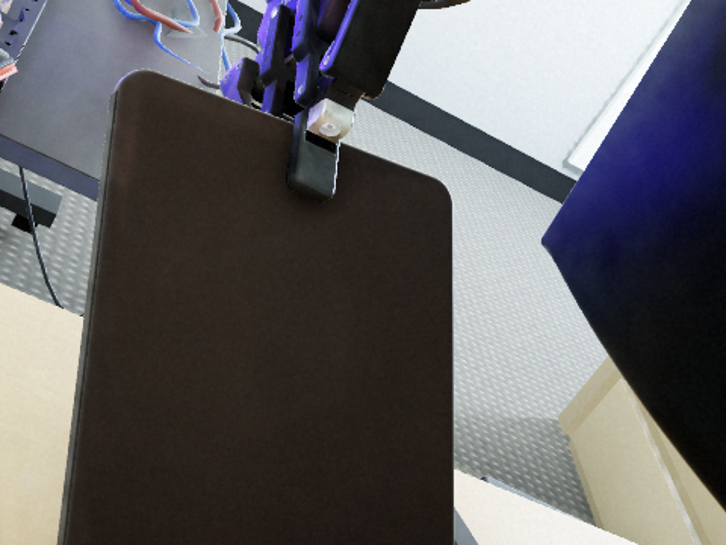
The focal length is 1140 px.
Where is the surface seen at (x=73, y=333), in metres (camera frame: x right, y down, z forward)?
(-0.145, 0.031, 0.573)

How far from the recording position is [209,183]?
0.46 metres

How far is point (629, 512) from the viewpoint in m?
2.23

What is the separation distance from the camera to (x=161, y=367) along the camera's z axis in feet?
1.40

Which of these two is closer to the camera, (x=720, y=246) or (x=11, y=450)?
(x=11, y=450)

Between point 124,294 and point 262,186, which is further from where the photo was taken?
point 262,186

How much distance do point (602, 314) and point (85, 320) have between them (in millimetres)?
286

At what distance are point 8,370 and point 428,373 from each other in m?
0.19

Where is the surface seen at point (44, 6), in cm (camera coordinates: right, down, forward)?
(-26.5, -22.1, 95.1)

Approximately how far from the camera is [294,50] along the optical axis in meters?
0.51

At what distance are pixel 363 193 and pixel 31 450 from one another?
7.21 inches

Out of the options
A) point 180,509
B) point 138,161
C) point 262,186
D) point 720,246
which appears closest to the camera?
point 180,509

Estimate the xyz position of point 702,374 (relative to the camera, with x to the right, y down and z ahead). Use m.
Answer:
(0.155, 0.047, 0.523)

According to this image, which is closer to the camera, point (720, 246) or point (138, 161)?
point (138, 161)

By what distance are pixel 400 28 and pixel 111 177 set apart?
0.14 metres

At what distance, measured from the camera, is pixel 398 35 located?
0.49 m

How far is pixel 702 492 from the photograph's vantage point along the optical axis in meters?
2.07

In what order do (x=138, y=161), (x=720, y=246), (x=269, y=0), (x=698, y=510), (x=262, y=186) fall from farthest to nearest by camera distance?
(x=698, y=510) > (x=269, y=0) > (x=720, y=246) > (x=262, y=186) > (x=138, y=161)

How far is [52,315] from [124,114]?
16.4 cm

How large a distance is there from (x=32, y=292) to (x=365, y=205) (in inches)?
59.96

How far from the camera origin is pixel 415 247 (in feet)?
1.72

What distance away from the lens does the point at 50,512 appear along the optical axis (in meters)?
0.47

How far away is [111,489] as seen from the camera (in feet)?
1.31
